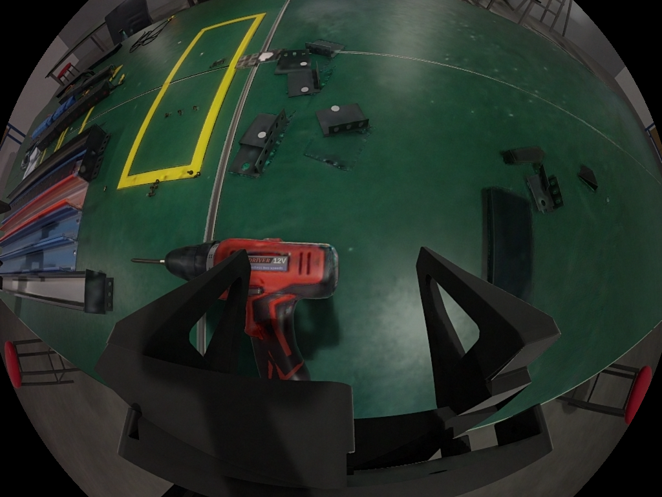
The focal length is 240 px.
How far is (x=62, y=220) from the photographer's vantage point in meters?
0.28

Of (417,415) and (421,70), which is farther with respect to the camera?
(421,70)

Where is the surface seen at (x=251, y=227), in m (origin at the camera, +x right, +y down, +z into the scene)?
(-0.092, -0.024, 0.264)

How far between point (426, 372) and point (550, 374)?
22.0cm

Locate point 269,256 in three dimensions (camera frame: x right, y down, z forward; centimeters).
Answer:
(-5.4, 0.7, 20.6)

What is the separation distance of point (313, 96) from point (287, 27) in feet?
0.95

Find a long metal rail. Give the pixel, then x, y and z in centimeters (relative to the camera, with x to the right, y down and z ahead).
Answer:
[70,290], at (-49.1, 8.0, 25.0)

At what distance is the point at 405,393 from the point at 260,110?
417mm

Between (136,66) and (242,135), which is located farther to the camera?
(136,66)

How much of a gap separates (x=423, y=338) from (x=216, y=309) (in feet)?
0.76

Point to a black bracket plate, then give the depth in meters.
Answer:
[344,120], 0.292 meters

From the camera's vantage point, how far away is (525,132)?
11.60 inches

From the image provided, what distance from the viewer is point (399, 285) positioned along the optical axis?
24.5 centimetres

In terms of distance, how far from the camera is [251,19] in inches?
15.60

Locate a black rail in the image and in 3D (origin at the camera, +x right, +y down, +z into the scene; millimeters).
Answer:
[81,143], at (-623, -260, 316)

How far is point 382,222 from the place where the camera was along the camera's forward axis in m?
0.26

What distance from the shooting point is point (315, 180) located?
0.27 m

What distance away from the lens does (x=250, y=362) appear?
0.755ft

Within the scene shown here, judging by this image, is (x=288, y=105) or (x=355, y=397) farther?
(x=288, y=105)

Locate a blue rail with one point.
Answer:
(69, 222)

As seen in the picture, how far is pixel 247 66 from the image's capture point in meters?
0.34
